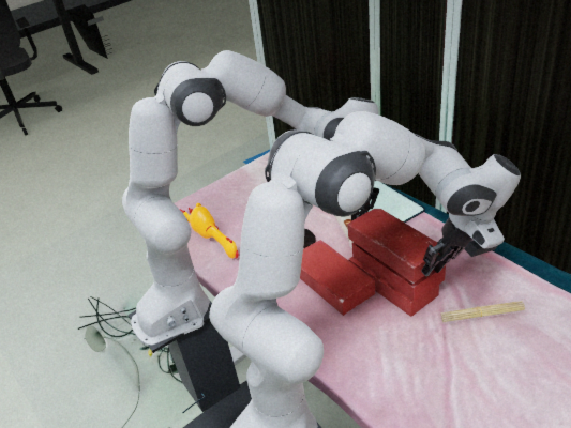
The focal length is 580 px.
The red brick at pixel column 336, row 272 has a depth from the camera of 1.6 m.
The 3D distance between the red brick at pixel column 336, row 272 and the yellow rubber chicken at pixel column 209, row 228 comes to 0.5 m.
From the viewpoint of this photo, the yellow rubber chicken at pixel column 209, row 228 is 1.8 m away.
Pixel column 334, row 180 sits 0.9 m from the camera.
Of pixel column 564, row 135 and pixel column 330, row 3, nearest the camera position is pixel column 564, row 135.
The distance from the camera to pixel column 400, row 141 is 1.0 m.
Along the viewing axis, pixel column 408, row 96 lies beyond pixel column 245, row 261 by 1.2 m.
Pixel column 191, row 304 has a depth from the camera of 1.5 m.
